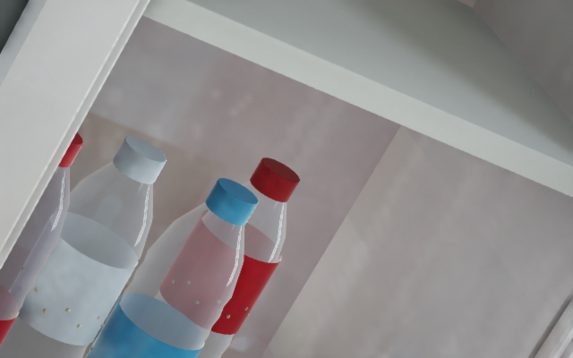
Along the viewing direction, how far away is the water bottle located at x=203, y=242, in metres? Roughly is fine.
1.4

Along the viewing direction, how far away is pixel x=525, y=235, in metres? Roughly is fine.
1.5

Along the viewing direction, how far away is pixel x=334, y=268, in metres? Roughly is fine.
1.7

Along the viewing direction, how far away is pixel x=447, y=139, in metres? Roughly is fine.
1.3

Along the viewing direction, how far away is pixel x=504, y=276, in metres? Roughly is fine.
1.5

Along the viewing direction, how far away is pixel x=39, y=170, in metres? Roughly is fine.
1.2

How far does pixel x=304, y=74 lie from the point of view of this shot, in metres? Roughly is fine.
1.3

Let me know the depth of pixel x=397, y=82. [metres] Roughly is fine.
1.3

